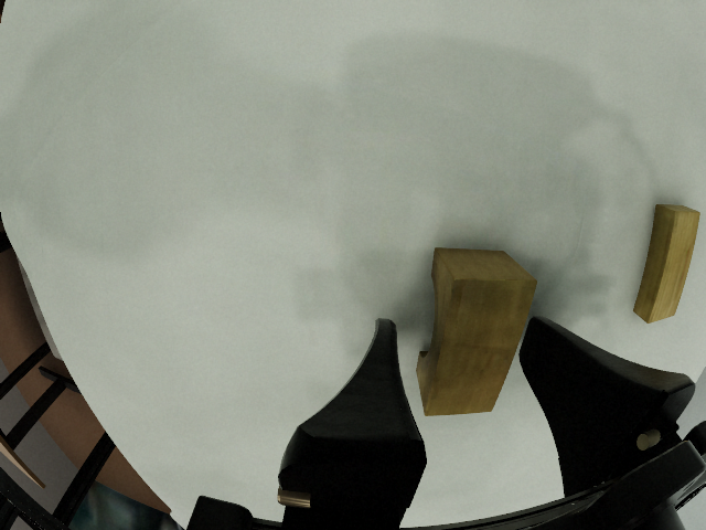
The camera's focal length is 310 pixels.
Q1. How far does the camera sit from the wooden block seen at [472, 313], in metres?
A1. 0.089 m

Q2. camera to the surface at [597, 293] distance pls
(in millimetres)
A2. 116 mm

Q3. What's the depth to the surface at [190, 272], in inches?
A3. 4.7 in

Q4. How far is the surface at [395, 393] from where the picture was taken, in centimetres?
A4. 6.3 cm

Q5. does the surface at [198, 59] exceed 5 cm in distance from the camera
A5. yes

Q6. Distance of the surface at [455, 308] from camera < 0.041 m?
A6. no

